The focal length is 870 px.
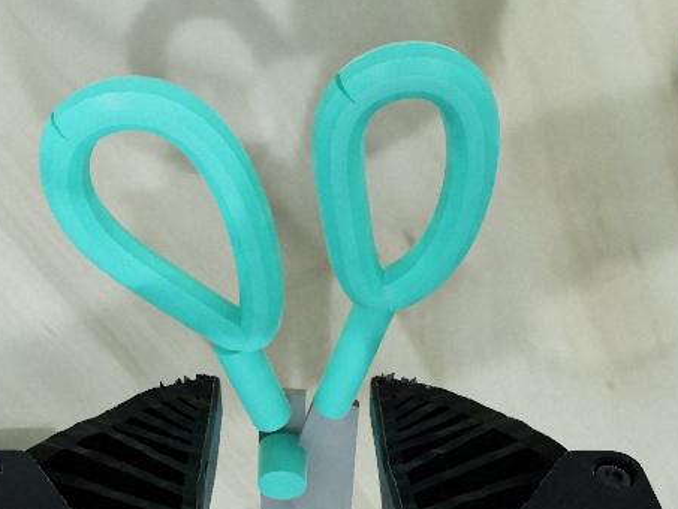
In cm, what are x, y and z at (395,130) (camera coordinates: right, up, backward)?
(1.5, 3.4, -24.0)

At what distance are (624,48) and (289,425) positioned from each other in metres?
0.130

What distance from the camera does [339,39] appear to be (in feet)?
0.726

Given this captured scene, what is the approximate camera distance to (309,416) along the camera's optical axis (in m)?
0.208

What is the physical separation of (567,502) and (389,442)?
45mm

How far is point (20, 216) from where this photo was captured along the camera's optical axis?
0.802ft

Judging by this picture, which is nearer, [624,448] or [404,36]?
[404,36]

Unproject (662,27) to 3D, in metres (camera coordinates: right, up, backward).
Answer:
(0.082, 0.058, -0.230)

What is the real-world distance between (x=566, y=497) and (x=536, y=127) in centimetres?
12.6

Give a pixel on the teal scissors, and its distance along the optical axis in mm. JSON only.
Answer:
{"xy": [309, 475], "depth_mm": 223}

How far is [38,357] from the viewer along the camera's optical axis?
280 mm

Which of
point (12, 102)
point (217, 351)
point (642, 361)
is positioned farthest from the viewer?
point (642, 361)

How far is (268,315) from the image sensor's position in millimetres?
179

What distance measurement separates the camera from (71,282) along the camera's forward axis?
0.262m

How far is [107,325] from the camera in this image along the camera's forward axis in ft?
0.901

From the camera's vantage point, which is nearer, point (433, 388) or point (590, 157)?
point (433, 388)

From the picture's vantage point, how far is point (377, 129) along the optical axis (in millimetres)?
239

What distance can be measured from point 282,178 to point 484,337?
0.312 feet
